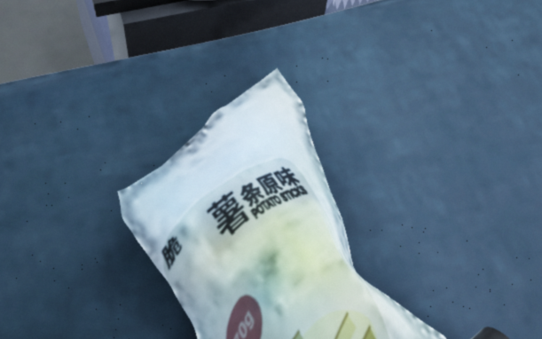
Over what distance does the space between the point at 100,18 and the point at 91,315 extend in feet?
2.08

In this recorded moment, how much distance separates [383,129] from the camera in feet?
1.49

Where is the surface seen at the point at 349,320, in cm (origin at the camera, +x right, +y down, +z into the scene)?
(3.7, 7.1, 35.5)

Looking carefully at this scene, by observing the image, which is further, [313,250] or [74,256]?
[74,256]

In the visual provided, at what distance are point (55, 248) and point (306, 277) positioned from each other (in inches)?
5.52

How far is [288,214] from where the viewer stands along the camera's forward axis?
362mm

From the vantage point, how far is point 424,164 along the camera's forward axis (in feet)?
1.46

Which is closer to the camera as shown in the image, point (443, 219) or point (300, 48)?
point (443, 219)

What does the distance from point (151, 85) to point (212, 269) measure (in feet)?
0.49

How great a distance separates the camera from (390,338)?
0.36 m

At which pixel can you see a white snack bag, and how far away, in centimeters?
(198, 212), 36.2 centimeters

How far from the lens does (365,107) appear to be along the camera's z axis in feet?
1.51

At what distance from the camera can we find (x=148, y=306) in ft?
1.28

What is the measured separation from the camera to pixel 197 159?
1.251 ft

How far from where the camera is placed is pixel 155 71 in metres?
0.46

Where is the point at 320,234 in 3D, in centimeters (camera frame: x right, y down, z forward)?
(2.4, 3.1, 36.3)

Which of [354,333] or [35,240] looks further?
[35,240]

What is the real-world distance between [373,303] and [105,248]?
145 millimetres
